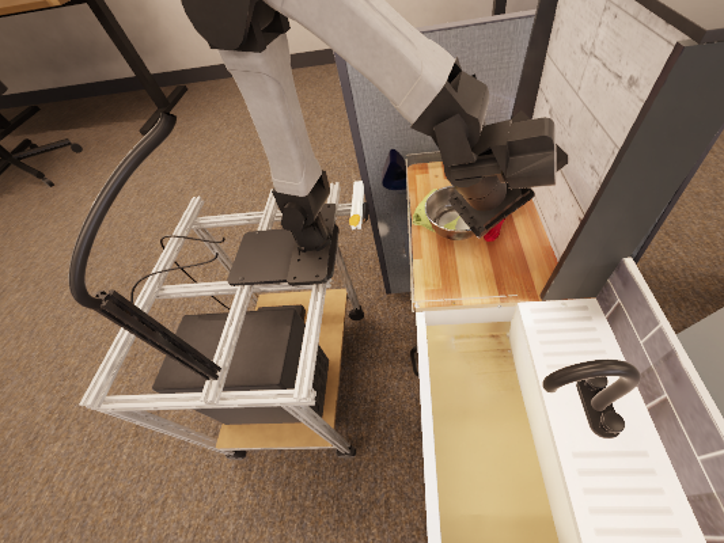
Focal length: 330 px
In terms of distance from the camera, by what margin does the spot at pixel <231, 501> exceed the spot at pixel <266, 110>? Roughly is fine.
19 inches
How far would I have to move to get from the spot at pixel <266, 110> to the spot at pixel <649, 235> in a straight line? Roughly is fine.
44 inches
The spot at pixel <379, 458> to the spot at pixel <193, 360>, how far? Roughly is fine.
24 inches
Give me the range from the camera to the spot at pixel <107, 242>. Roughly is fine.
67 inches
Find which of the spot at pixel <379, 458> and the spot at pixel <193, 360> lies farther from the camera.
The spot at pixel <379, 458>
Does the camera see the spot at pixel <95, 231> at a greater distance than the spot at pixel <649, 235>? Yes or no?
No
